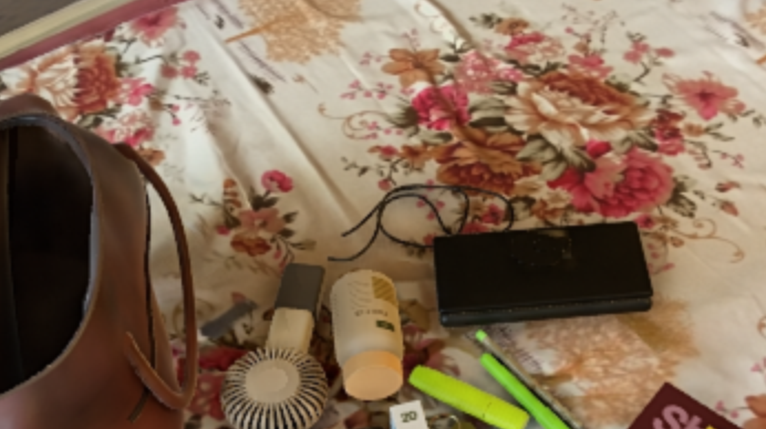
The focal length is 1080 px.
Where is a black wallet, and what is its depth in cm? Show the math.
Location: (583, 255)
Edge pixels: (436, 282), (648, 266)
Size in pixels = √((648 − 436)² + (282 − 266)²) = 213 px
True size ≈ 19.1 cm
Depth = focal length × true size ÷ size in pixels = 1080 × 19.1 ÷ 213 = 96.8 cm
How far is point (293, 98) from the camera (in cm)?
114.7
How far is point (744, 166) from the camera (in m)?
1.086
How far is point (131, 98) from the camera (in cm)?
112.8
